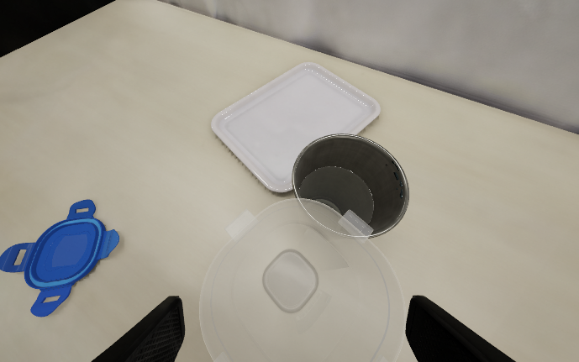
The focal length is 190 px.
Operator: Checking: how far is the blue lid located at x=56, y=255 from my camera right now?
(a) 0.891 metres (b) 0.565 metres (c) 0.358 metres (d) 0.227 metres
Robot: d
Operator: Guess how far the white tray located at x=271, y=117 is from the lens.
(a) 0.333 metres (b) 0.468 metres
Robot: a
Operator: Find the real distance, not the image one, between the blue lid located at x=56, y=255 and the white tray located at x=271, y=117.
(a) 1.115 metres (b) 0.192 metres (c) 0.346 metres (d) 0.621 metres
Robot: c
Operator: Which is at a greater distance from the camera, the point at x=53, y=130 or the point at x=172, y=40?
(a) the point at x=53, y=130 (b) the point at x=172, y=40
Robot: b
Operator: Find the depth of the point at x=165, y=23.
(a) 0.465 metres (b) 0.859 metres
Robot: a
Operator: How far back is the point at x=29, y=103 relative to the point at x=486, y=336, as seen by the camera?
(a) 0.126 metres (b) 0.581 metres (c) 0.349 metres (d) 0.209 metres
Robot: a
Operator: Which of the point at x=224, y=55 or the point at x=44, y=222 is the shorter distance from the camera?
(a) the point at x=44, y=222 (b) the point at x=224, y=55
Robot: a
